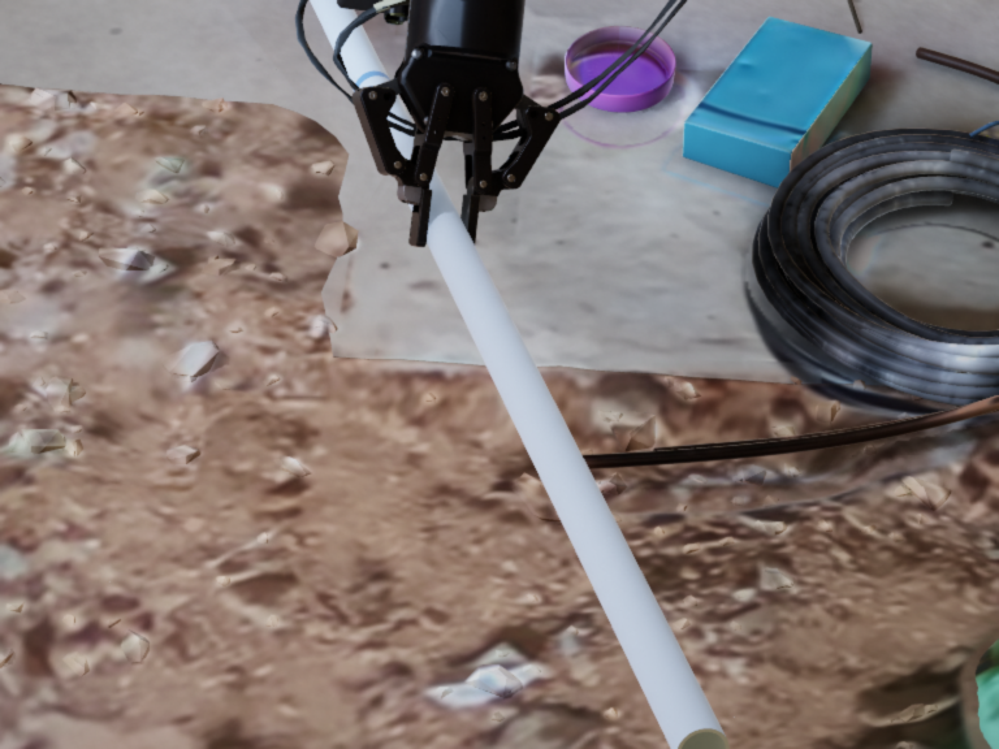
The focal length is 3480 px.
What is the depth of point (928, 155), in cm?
257.6
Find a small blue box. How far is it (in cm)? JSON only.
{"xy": [773, 105], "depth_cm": 262.3}
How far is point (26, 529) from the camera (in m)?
2.303
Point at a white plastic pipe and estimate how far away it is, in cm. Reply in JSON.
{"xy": [623, 606], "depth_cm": 181.3}
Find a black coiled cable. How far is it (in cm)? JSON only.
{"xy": [834, 189], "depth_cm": 256.0}
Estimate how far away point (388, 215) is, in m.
2.576
